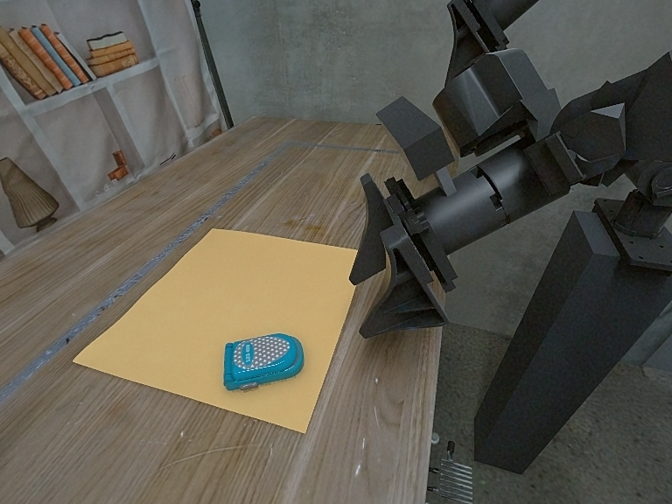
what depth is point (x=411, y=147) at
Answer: about 8 inches
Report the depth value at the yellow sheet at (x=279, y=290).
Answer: about 19 inches
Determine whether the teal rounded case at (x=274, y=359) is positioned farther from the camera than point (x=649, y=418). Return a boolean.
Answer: false
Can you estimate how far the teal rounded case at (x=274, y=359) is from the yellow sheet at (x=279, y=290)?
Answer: about 6 inches
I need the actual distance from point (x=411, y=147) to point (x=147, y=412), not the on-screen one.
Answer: about 15 inches
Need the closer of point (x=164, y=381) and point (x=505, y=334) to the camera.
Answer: point (x=164, y=381)
